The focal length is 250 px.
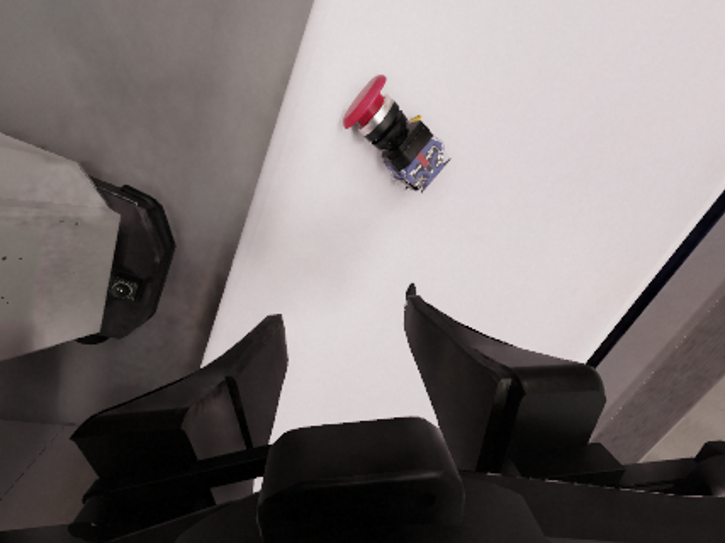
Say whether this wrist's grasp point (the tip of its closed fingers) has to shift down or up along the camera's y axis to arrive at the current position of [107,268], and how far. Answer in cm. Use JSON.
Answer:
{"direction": "up", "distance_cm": 2.9}

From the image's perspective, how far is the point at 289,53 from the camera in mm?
747

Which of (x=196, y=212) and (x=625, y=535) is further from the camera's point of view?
(x=196, y=212)

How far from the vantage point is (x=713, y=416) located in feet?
1.037

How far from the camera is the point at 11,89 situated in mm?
597

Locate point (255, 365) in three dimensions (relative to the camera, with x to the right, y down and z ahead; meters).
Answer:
(-0.036, 0.031, 0.080)

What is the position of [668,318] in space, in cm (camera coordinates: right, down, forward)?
(36.7, 5.8, 34.2)

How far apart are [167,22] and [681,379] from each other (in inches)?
48.33

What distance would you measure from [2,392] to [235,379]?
5.189 feet

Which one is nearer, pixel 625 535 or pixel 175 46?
pixel 625 535

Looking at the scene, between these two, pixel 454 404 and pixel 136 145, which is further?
pixel 136 145

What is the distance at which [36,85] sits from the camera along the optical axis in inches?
23.98

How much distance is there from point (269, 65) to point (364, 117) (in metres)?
0.826

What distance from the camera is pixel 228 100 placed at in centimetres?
74.2

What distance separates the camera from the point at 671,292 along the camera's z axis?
1.137ft

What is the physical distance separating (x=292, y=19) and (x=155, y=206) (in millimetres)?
686

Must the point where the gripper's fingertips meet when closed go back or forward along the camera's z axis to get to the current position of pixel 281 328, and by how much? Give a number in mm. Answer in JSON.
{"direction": "back", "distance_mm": 18}

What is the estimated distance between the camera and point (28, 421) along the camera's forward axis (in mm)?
899

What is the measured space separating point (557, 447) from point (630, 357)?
1.401 feet

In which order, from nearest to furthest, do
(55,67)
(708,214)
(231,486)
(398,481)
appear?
(398,481) → (231,486) → (708,214) → (55,67)

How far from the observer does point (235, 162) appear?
80.2 cm

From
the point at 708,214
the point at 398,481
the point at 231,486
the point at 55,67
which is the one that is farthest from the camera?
the point at 55,67

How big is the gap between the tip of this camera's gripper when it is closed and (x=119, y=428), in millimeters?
87

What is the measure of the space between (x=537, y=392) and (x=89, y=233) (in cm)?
96.1

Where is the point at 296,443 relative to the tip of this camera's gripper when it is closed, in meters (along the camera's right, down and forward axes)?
(0.004, -0.005, -0.098)

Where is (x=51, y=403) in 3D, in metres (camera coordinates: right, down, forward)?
(-1.231, 0.517, 0.900)

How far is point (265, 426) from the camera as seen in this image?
0.086m
